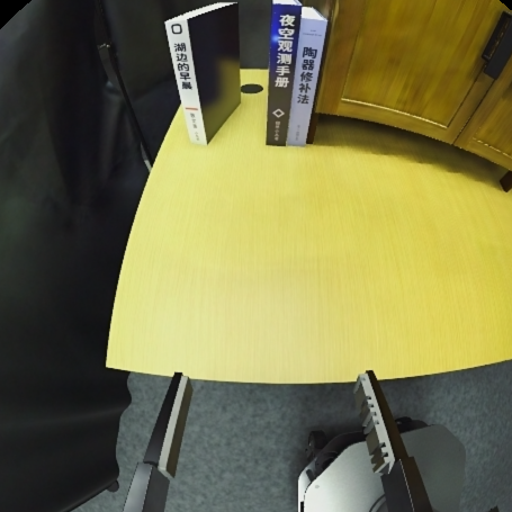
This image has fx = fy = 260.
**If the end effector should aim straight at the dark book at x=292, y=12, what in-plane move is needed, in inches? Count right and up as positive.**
(1.1, 11.3)

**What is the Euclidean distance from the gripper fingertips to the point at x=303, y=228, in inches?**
11.4

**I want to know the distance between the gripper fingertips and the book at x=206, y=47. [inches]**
17.5

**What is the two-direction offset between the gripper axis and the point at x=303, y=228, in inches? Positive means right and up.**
(2.0, -0.9)

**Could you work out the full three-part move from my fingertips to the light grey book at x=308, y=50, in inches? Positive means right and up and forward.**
(2.2, 9.6, 12.0)

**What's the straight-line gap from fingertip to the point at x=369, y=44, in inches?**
16.3

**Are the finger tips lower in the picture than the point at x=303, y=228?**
yes

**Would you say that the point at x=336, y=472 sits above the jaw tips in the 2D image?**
no

